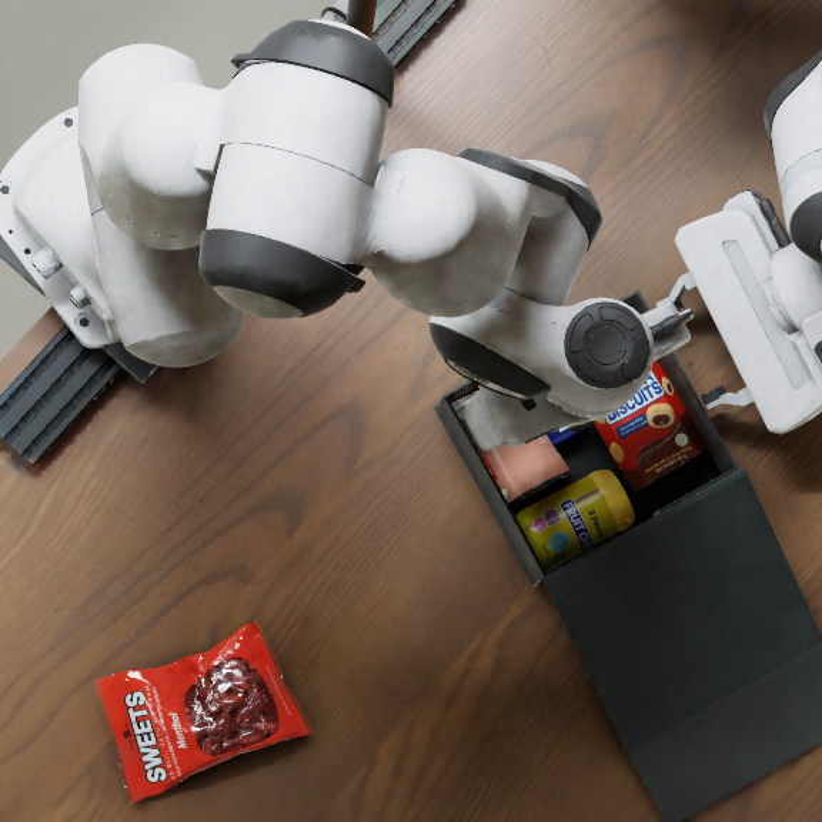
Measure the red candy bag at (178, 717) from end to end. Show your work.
Actual span ~ 15.5 cm
Edge pixels: (112, 742), (282, 679)
Span in pixels = sqrt((282 - 112)**2 + (742 - 679)**2) = 181 px
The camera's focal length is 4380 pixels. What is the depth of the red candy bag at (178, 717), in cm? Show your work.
Depth = focal length * actual span / span in pixels = 4380 * 15.5 / 181 = 375.1 cm
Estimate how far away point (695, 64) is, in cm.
391.2
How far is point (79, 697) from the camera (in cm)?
377.5
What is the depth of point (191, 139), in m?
3.17
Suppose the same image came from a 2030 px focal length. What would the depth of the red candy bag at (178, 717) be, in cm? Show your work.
Depth = focal length * actual span / span in pixels = 2030 * 15.5 / 181 = 173.8 cm
